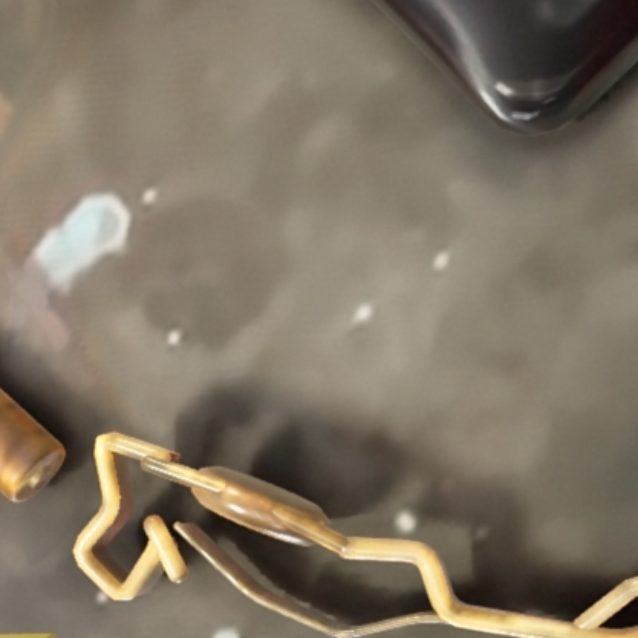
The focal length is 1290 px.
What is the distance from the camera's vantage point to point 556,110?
0.733ft

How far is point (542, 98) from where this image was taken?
0.221 m

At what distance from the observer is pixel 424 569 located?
215 mm

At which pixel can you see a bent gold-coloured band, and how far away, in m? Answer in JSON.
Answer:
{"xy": [247, 498], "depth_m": 0.215}

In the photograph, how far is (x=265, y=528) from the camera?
0.216 metres

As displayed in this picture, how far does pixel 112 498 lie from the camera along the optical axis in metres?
0.227

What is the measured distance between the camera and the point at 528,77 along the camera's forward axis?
8.69 inches

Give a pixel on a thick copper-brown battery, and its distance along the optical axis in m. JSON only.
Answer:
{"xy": [14, 459], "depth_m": 0.237}

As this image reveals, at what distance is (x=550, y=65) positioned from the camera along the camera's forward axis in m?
0.220

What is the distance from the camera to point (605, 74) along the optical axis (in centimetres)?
22.5
